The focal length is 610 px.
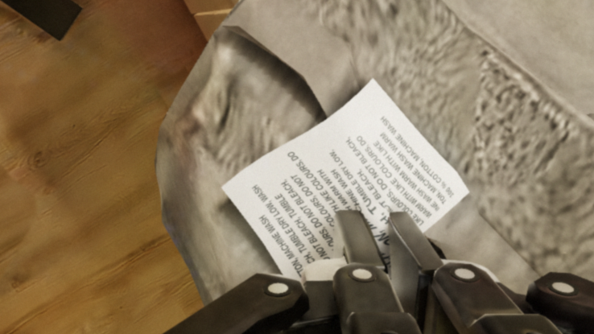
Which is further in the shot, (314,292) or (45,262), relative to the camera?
(45,262)

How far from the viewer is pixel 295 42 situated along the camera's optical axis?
17.3 cm

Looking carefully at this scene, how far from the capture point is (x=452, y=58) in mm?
195

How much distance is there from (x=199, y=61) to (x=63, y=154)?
2.998 feet

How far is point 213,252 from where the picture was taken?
0.206 metres

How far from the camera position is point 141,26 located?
3.281 feet

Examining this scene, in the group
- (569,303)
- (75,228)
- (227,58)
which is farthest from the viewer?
(75,228)

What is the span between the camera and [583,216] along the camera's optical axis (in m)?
0.186

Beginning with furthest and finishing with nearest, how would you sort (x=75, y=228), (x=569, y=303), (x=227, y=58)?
(x=75, y=228)
(x=227, y=58)
(x=569, y=303)

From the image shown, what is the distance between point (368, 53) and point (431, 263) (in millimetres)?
70

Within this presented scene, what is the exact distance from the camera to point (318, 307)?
0.126 metres

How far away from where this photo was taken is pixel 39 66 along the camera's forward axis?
0.975 meters

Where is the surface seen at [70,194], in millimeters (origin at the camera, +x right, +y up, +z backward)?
(-397, -48, -1035)

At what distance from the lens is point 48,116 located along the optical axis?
0.997 metres

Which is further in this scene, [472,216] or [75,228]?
[75,228]

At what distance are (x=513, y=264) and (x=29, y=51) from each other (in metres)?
0.949

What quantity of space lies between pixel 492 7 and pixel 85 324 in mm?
1063

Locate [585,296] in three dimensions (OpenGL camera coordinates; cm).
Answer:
(5.6, -2.5, -12.2)

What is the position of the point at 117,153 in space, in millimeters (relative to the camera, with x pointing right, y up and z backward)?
(-313, 24, -1039)

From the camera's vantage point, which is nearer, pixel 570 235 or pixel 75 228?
pixel 570 235

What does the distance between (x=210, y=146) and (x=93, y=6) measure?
0.876 m

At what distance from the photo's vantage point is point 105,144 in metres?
1.030

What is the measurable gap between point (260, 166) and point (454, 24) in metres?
0.077
